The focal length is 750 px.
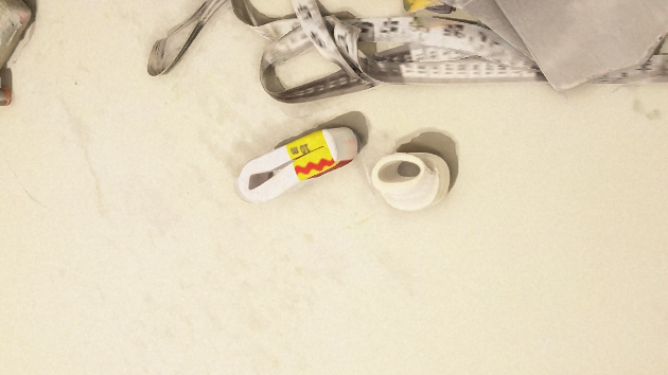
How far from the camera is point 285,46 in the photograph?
0.628m

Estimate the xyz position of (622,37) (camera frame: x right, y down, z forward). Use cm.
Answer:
(19.2, -10.0, 50.8)

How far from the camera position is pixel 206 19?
0.665 meters

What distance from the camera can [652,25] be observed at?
501mm

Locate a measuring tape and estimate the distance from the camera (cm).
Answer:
(437, 55), 57.7 cm

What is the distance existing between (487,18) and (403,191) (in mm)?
137

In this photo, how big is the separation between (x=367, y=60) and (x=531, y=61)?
12.6cm

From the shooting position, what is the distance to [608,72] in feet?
1.704

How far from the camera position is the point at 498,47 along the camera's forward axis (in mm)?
552

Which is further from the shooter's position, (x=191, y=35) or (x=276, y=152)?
(x=191, y=35)

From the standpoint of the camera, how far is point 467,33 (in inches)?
22.10

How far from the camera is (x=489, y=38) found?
0.554 m

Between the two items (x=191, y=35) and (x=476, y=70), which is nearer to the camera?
(x=476, y=70)

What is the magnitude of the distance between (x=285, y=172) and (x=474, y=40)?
17.7 centimetres

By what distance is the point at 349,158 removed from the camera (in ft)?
1.994

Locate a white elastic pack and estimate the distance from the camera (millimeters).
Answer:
(287, 168), 603 millimeters

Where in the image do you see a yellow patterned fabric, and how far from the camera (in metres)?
(424, 2), 0.559 metres

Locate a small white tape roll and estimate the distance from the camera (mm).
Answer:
(419,188), 561 mm

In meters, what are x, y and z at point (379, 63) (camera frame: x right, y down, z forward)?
(0.035, -0.098, 0.591)

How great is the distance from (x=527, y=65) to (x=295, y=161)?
190 millimetres

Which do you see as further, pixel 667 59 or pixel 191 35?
pixel 191 35
